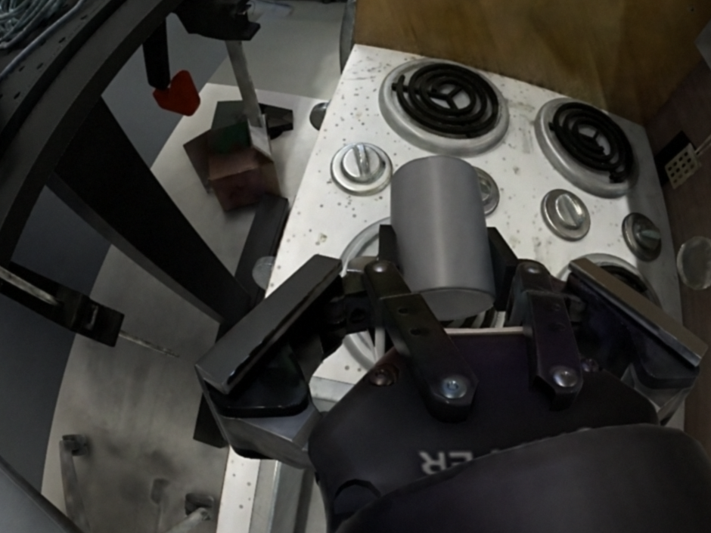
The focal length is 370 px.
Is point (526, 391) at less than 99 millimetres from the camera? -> Yes
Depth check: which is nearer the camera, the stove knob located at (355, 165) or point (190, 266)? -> The stove knob located at (355, 165) is closer.
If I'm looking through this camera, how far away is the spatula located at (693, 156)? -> That's 216 millimetres.
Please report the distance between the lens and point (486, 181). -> Approximately 288 millimetres.
